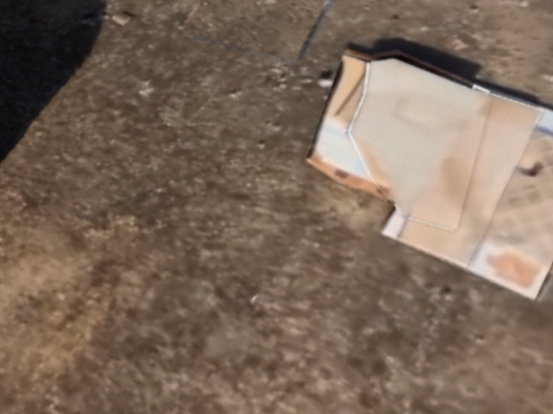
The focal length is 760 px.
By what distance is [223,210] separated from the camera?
43.81 inches

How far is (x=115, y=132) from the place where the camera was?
47.22 inches

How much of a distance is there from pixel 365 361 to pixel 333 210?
0.762 feet

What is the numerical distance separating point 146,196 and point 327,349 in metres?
0.359

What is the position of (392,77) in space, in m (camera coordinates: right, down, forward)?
(0.186, -0.207, 1.209)

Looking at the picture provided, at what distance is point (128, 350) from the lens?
1.006 m

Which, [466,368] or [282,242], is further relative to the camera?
[282,242]

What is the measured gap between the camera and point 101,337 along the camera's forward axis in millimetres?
1018

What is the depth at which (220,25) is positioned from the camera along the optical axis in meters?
1.311

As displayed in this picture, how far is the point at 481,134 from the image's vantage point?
114.7 centimetres

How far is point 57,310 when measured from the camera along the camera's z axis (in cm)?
104.2

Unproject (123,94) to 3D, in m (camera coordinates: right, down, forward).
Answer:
(-0.252, -0.186, 1.240)

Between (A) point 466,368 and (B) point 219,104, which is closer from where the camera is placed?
(A) point 466,368

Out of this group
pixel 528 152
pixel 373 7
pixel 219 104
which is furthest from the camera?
pixel 373 7

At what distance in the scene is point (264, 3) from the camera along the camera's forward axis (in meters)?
1.334

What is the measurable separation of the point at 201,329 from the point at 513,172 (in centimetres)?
50.8

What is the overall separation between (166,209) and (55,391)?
300mm
